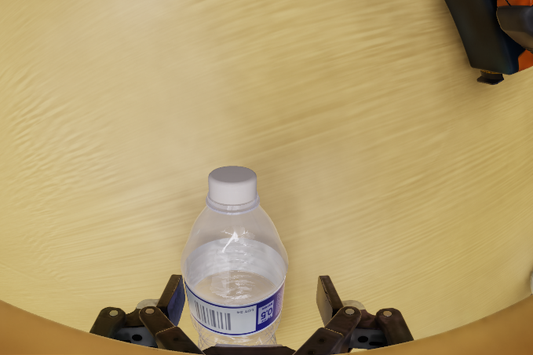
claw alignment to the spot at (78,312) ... 7.4 inches left / 3.9 inches down
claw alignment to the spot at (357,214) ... 3.1 inches right / 1.4 inches up
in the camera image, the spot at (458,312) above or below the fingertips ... below
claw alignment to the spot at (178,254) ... 2.2 inches left / 0.1 inches up
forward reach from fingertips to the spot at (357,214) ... 0.9 inches
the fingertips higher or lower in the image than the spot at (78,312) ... higher
